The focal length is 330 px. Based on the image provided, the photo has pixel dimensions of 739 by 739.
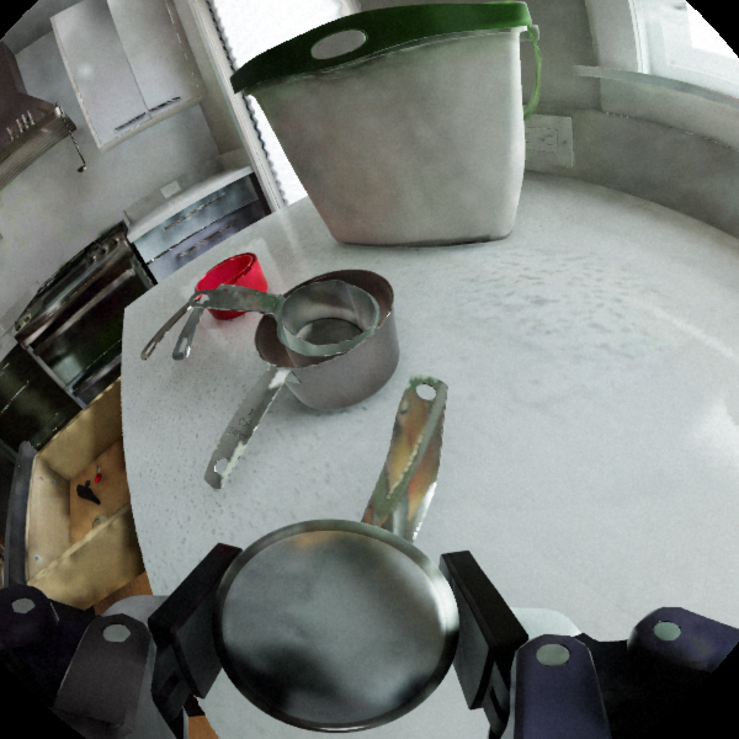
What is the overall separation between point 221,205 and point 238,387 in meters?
1.512

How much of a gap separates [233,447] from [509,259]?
25.3 centimetres

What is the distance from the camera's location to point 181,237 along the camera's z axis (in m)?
1.300

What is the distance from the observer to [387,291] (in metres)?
0.195

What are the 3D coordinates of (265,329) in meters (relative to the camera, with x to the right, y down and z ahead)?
(-0.066, -0.025, 0.200)

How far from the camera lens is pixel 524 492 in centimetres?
13.5

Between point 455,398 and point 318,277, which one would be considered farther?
point 318,277

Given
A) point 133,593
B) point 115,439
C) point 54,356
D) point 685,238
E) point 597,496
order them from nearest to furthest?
1. point 597,496
2. point 685,238
3. point 115,439
4. point 133,593
5. point 54,356

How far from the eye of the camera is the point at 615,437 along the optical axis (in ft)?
0.442

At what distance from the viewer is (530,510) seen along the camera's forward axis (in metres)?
0.128

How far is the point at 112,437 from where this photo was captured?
44.5 cm

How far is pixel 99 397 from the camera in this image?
1.325ft

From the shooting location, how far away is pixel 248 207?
1.439 meters

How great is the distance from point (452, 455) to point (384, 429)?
0.132 ft

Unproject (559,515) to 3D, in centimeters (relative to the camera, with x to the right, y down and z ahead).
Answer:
(8.6, 6.7, 12.2)

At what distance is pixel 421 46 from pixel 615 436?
27.0cm

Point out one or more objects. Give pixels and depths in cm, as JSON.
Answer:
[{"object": "oven door", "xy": [64, 360], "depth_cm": 109.4}, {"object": "small metal measuring cup", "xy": [351, 319], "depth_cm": 22.1}, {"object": "large measuring cup", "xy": [373, 360], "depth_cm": 17.6}, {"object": "white bin", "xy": [411, 152], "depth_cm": 21.6}]

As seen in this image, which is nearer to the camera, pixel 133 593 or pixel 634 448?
pixel 634 448
